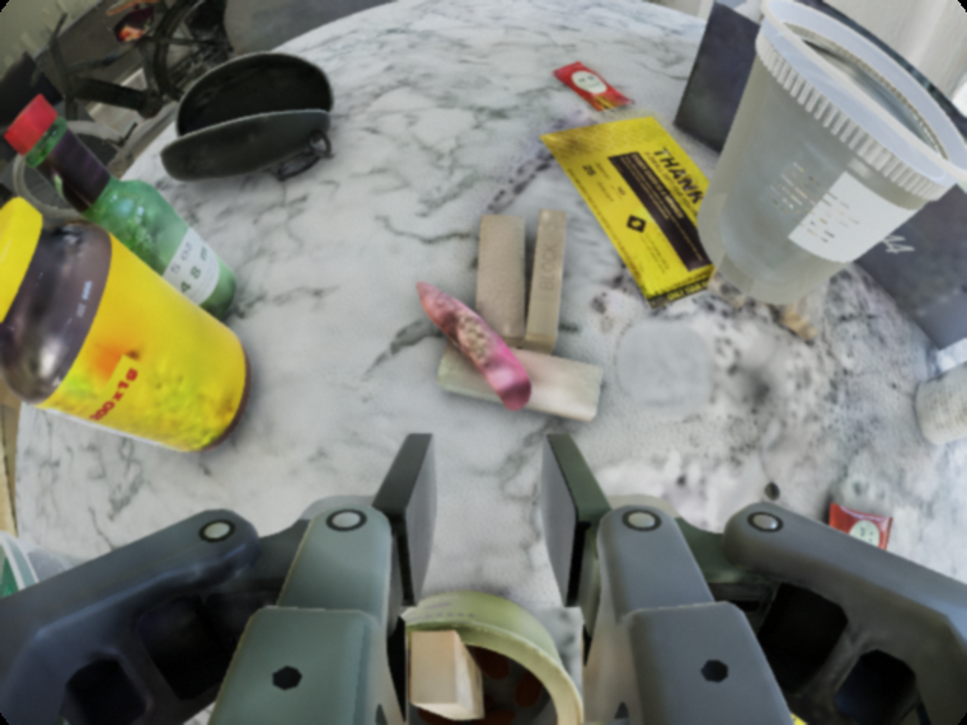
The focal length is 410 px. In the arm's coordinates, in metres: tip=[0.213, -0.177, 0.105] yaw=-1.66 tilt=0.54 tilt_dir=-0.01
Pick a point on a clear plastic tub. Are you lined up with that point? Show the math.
Clear plastic tub: at (807, 129)
Spot straight below the gripper: (496, 488)
Error right in the image ≈ 0.120 m
Error up in the image ≈ 0.107 m
Image right, in the arm's axes = (cos(yaw), sin(yaw)) = (cos(-1.66), sin(-1.66)) = (-0.089, -0.996)
Image up, in the arm's axes = (-sin(yaw), cos(yaw)) = (0.996, -0.089)
Move = error right × image right + error up × image up = 0.120 × (-0.089, -0.996) + 0.107 × (0.996, -0.089) = (0.096, -0.129) m
New position = tip + move = (0.213, -0.177) + (0.096, -0.129) = (0.309, -0.306) m
Length of the move = √(0.096² + (-0.129)²) = 0.161 m
Lined up (within 0.02 m)? 0.161 ≥ 0.02, so no
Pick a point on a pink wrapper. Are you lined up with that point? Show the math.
Pink wrapper: at (503, 370)
Spot straight below the gripper: (496, 488)
Error right in the image ≈ 0.004 m
Error up in the image ≈ 0.053 m
Image right, in the arm's axes = (cos(yaw), sin(yaw)) = (cos(-1.66), sin(-1.66)) = (-0.089, -0.996)
Image up, in the arm's axes = (-sin(yaw), cos(yaw)) = (0.996, -0.089)
Move = error right × image right + error up × image up = 0.004 × (-0.089, -0.996) + 0.053 × (0.996, -0.089) = (0.052, -0.009) m
New position = tip + move = (0.213, -0.177) + (0.052, -0.009) = (0.265, -0.186) m
Length of the move = √(0.052² + (-0.009)²) = 0.053 m
Lined up (within 0.02 m)? 0.053 ≥ 0.02, so no
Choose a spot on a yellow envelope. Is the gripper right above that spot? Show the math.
Yellow envelope: at (664, 195)
Spot straight below the gripper: (496, 488)
Error right in the image ≈ 0.115 m
Error up in the image ≈ 0.179 m
Image right, in the arm's axes = (cos(yaw), sin(yaw)) = (cos(-1.66), sin(-1.66)) = (-0.089, -0.996)
Image up, in the arm's axes = (-sin(yaw), cos(yaw)) = (0.996, -0.089)
Move = error right × image right + error up × image up = 0.115 × (-0.089, -0.996) + 0.179 × (0.996, -0.089) = (0.168, -0.130) m
New position = tip + move = (0.213, -0.177) + (0.168, -0.130) = (0.381, -0.307) m
Length of the move = √(0.168² + (-0.130)²) = 0.212 m
Lined up (within 0.02 m)? 0.212 ≥ 0.02, so no
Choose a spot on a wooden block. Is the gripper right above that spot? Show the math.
Wooden block: at (538, 340)
Spot straight below the gripper: (496, 488)
Error right in the image ≈ 0.021 m
Error up in the image ≈ 0.067 m
Image right, in the arm's axes = (cos(yaw), sin(yaw)) = (cos(-1.66), sin(-1.66)) = (-0.089, -0.996)
Image up, in the arm's axes = (-sin(yaw), cos(yaw)) = (0.996, -0.089)
Move = error right × image right + error up × image up = 0.021 × (-0.089, -0.996) + 0.067 × (0.996, -0.089) = (0.065, -0.027) m
New position = tip + move = (0.213, -0.177) + (0.065, -0.027) = (0.278, -0.204) m
Length of the move = √(0.065² + (-0.027)²) = 0.070 m
Lined up (within 0.02 m)? 0.070 ≥ 0.02, so no
